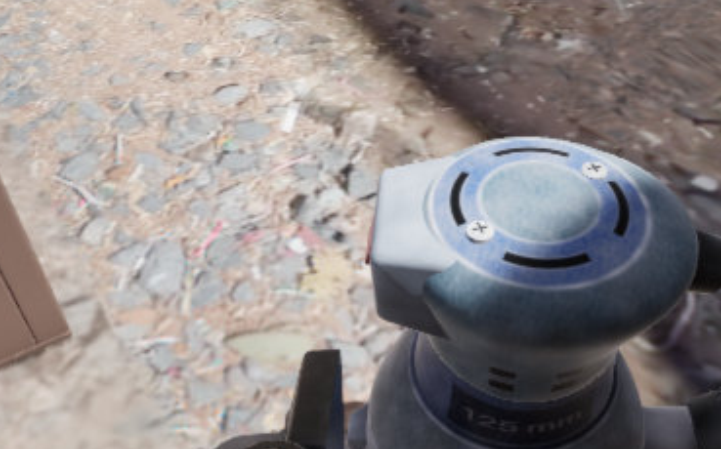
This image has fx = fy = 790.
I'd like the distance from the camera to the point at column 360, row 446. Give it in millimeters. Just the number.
274
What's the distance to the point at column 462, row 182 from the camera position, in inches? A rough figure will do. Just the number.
8
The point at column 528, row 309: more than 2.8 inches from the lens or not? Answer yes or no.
yes
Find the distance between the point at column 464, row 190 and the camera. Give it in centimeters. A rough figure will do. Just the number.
20
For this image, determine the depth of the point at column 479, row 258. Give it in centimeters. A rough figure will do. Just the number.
19
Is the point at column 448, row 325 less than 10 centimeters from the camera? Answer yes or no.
no
